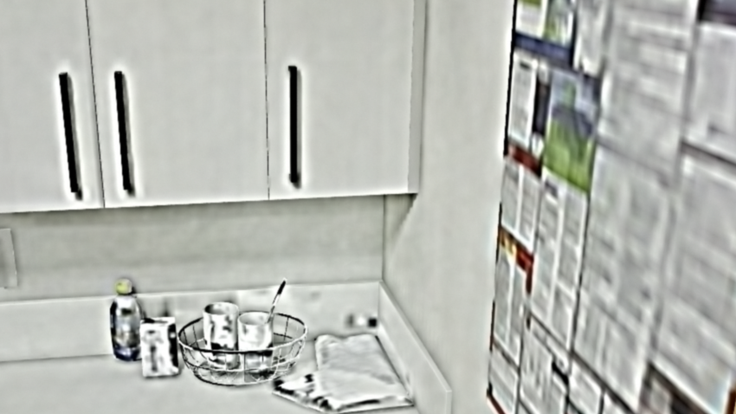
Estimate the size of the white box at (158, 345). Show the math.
Physical size ≈ 14.3 cm
Edges: (157, 317), (161, 375)
Size in pixels = √((161 - 157)² + (375 - 317)²) = 58 px
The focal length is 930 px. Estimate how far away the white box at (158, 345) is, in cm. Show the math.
Depth = focal length × physical size / size in pixels = 930 × 14.3 / 58 = 229.3 cm
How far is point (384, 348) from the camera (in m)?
2.434
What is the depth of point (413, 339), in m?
2.119
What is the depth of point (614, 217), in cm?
113.2
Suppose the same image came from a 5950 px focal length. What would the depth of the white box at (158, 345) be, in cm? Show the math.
Depth = focal length × physical size / size in pixels = 5950 × 14.3 / 58 = 1467.0 cm
